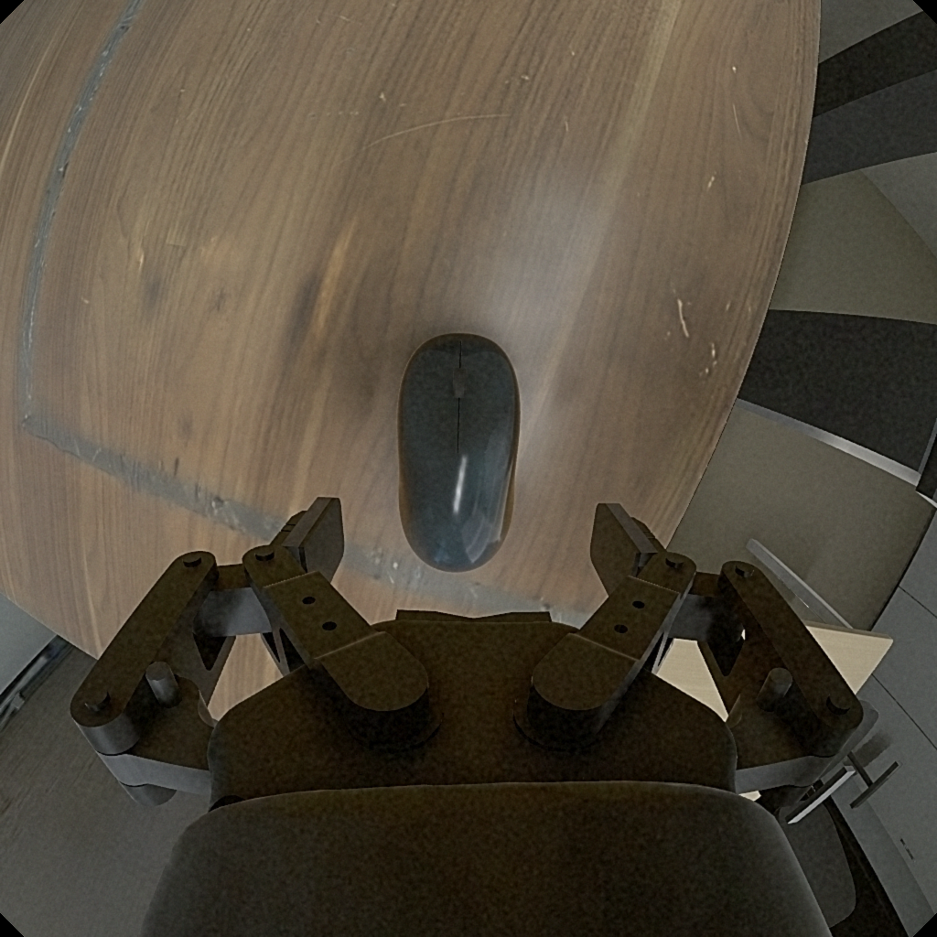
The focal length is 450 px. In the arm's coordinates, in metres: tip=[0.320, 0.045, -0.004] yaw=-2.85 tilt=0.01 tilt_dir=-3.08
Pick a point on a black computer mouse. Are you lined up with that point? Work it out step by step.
Black computer mouse: at (449, 434)
Going straight down, the gripper lands at: (466, 480)
Error right in the picture ≈ -0.008 m
Error up in the picture ≈ 0.018 m
Picture right, in the arm's axes = (cos(yaw), sin(yaw)) = (cos(-2.85), sin(-2.85)) = (-0.958, -0.287)
Picture up, in the arm's axes = (-sin(yaw), cos(yaw)) = (0.287, -0.958)
Move = error right × picture right + error up × picture up = -0.008 × (-0.958, -0.287) + 0.018 × (0.287, -0.958) = (0.013, -0.015) m
Goal = tip + move = (0.320, 0.045) + (0.013, -0.015) = (0.333, 0.030) m
Distance to move = √(0.013² + (-0.015)²) = 0.01985 m
Lined up (within 0.02 m)? 0.01985 < 0.02, so yes
